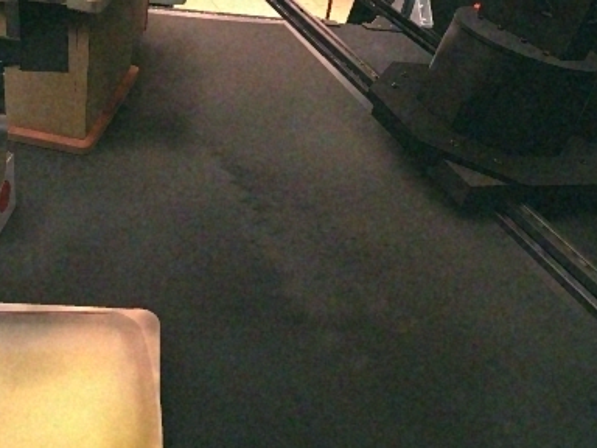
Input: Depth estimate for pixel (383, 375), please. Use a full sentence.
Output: From where the picture was taken, pixel (383, 375) is about 322 mm away.
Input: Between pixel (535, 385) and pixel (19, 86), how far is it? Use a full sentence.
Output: The distance separating pixel (19, 86) and pixel (535, 385) is roughly 362 mm.
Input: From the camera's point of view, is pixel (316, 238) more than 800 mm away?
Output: no
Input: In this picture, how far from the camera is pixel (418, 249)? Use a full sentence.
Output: The camera sees pixel (418, 249) at a depth of 423 mm.
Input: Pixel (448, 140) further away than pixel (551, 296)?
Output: yes
